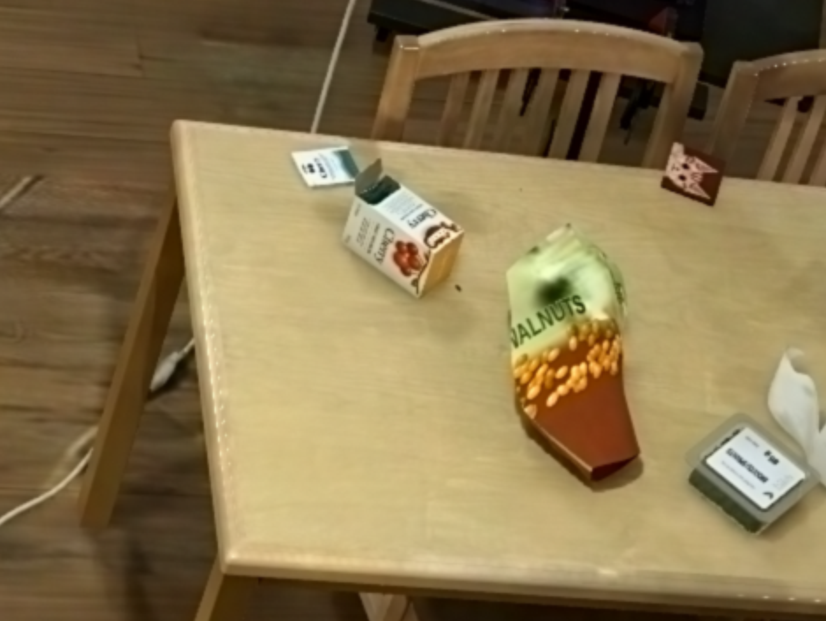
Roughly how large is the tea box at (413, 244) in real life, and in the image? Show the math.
Physical size ≈ 16.4 cm
Opposite edges: (355, 194), (448, 275)
Size in the image = √((448 - 355)² + (275 - 194)²) = 123 px
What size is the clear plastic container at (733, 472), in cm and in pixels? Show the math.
Physical size ≈ 14.1 cm
Opposite edges: (704, 437), (790, 508)
Size in the image = √((790 - 704)² + (508 - 437)²) = 112 px
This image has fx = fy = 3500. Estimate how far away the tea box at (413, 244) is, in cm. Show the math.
Distance from the camera = focal length · physical size / size in the image = 3500 · 16.4 / 123 = 466.7 cm
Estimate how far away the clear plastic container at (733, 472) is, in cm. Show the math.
Distance from the camera = focal length · physical size / size in the image = 3500 · 14.1 / 112 = 440.6 cm
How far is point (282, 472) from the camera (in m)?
4.226
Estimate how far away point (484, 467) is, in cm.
432.5
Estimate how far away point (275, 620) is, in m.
5.056
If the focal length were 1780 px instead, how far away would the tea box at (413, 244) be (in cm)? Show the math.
Distance from the camera = focal length · physical size / size in the image = 1780 · 16.4 / 123 = 237.3 cm
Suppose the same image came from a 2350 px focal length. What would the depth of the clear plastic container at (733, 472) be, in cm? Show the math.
Distance from the camera = focal length · physical size / size in the image = 2350 · 14.1 / 112 = 295.8 cm
